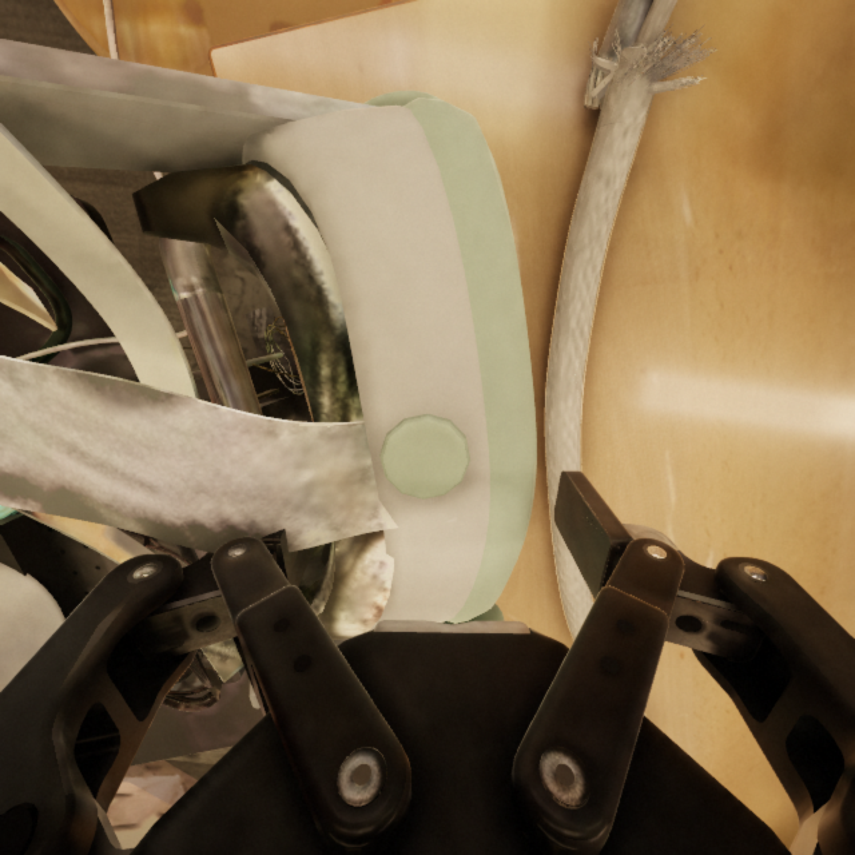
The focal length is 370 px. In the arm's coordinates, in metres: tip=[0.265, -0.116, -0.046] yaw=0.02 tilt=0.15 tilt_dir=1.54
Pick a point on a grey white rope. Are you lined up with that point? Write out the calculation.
Grey white rope: pixel (635, 64)
Where the gripper would land: (435, 443)
Gap right in the image ~ 0.072 m
Gap up in the image ~ 0.150 m
Image right, in the arm's axes = (cos(yaw), sin(yaw)) = (cos(0.02), sin(0.02)) = (1.000, 0.020)
Image up, in the arm's axes = (-sin(yaw), cos(yaw)) = (-0.020, 1.000)
Move = gap right * image right + gap up * image up = 0.072 * (1.000, 0.020) + 0.150 * (-0.020, 1.000) = (0.069, 0.151) m
Target = tip + move = (0.265, -0.116) + (0.069, 0.151) = (0.334, 0.035) m
Distance to move = sqrt(0.069**2 + 0.151**2) = 0.166 m
Lined up (within 0.02 m)? 0.166 >= 0.02, so no
